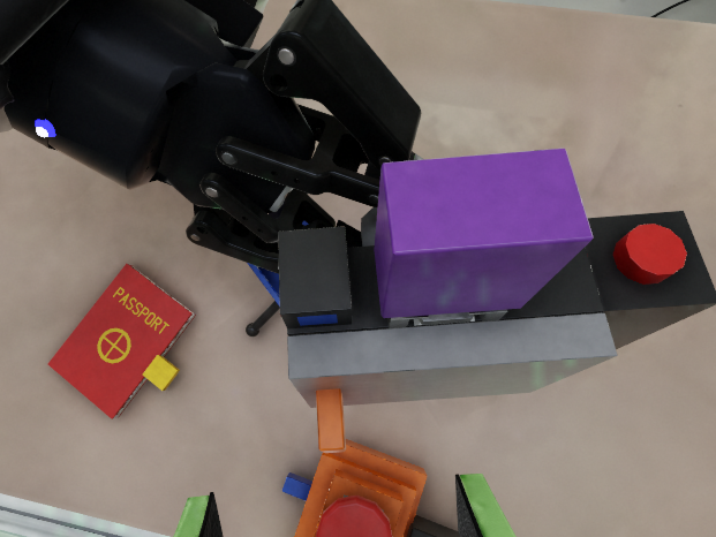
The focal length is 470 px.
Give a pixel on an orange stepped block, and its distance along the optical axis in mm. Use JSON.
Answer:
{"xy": [355, 490], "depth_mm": 372}

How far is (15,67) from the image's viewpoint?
142 millimetres

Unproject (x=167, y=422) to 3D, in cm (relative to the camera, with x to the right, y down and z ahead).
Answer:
(-18.6, 15.0, 44.5)

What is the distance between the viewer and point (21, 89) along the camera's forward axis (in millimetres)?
145

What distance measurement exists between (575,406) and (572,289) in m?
0.321

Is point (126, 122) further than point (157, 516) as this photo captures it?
No

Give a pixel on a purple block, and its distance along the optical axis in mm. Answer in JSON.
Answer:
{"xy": [484, 262], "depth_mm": 116}

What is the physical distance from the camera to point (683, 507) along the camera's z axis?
0.424 m

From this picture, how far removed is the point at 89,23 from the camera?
14.3 centimetres

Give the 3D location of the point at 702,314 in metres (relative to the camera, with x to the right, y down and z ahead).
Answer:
(0.318, 0.042, 0.456)

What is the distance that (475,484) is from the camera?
0.443 ft

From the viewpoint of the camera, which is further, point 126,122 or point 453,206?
point 126,122

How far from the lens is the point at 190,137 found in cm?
18.0

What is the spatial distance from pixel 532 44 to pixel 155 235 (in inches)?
17.60

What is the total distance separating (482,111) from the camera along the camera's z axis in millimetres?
499

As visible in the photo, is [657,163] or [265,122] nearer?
[265,122]

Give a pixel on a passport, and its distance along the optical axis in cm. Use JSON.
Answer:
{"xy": [98, 357], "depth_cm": 44.4}

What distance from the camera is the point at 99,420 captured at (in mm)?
446

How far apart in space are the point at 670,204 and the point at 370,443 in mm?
369

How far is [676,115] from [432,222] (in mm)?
506
